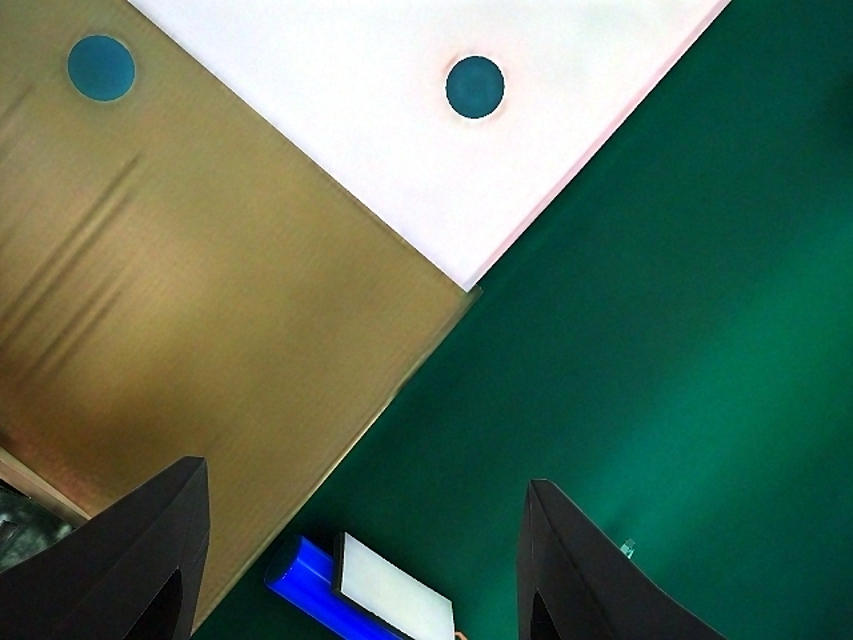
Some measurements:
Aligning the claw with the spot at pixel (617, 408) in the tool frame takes 7.7 centimeters to the right and 10.8 centimeters down.
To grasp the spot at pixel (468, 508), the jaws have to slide right.
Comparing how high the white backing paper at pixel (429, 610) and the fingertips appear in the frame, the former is lower.
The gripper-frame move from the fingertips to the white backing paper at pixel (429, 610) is 0.9 centimeters to the right, 16.7 centimeters down and 13.6 centimeters forward.
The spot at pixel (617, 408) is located 22.2 centimeters from the end effector's fingertips.
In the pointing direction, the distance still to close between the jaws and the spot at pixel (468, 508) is 15.8 centimeters.
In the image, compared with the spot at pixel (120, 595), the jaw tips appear higher.
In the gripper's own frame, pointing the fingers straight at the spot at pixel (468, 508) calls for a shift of 2.3 centimeters to the right and 13.9 centimeters down.
